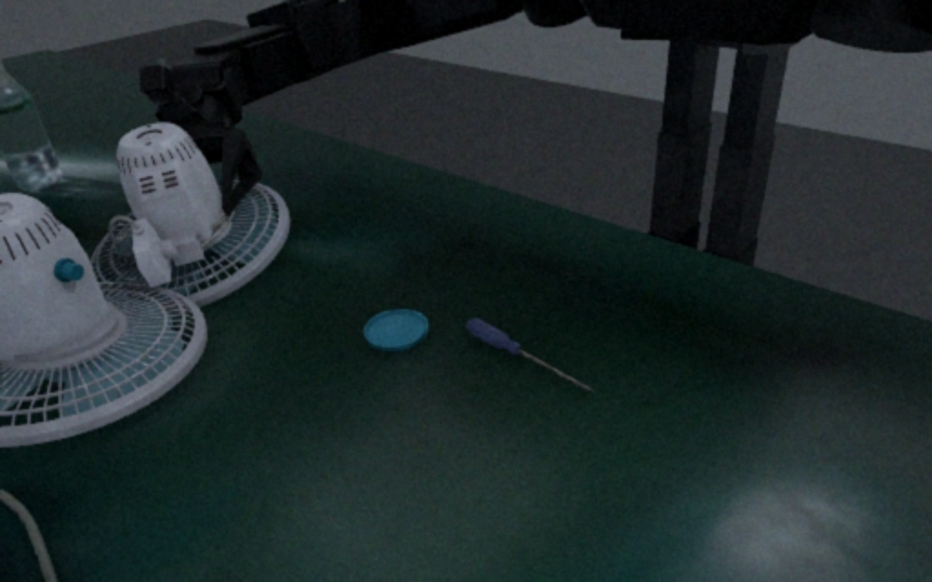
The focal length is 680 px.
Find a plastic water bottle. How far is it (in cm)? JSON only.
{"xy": [30, 153], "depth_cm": 94.6}
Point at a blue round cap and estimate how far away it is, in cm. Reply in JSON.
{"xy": [410, 324], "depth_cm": 63.2}
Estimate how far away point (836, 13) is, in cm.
64.5
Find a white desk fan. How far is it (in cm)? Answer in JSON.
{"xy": [151, 188], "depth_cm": 63.8}
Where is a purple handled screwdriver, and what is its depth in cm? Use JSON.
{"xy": [514, 348], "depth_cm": 57.9}
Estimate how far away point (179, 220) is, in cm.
65.9
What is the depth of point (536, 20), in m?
0.924
